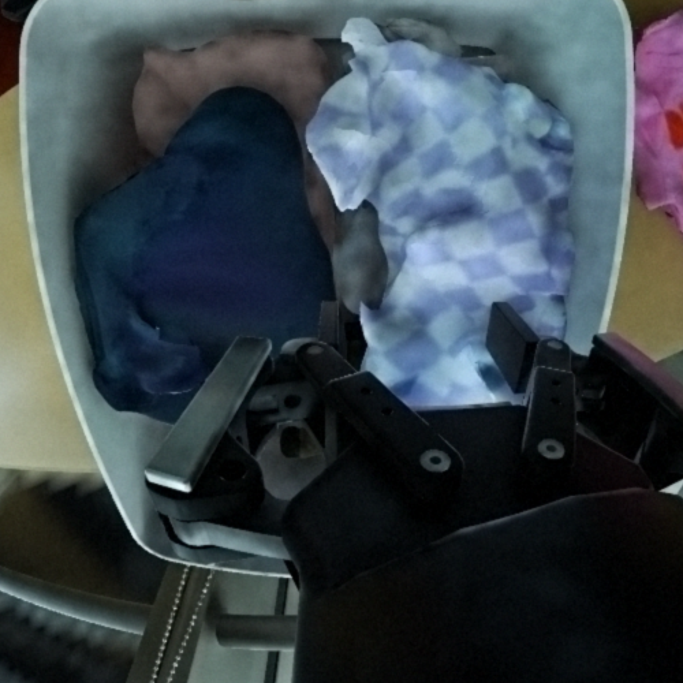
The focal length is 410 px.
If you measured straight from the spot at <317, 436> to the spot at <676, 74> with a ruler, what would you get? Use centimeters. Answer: Approximately 39.5 centimeters.
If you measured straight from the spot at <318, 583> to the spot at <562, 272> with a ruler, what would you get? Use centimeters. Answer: Approximately 20.3 centimeters.
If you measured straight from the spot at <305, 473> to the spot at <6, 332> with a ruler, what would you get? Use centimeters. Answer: Approximately 37.7 centimeters.
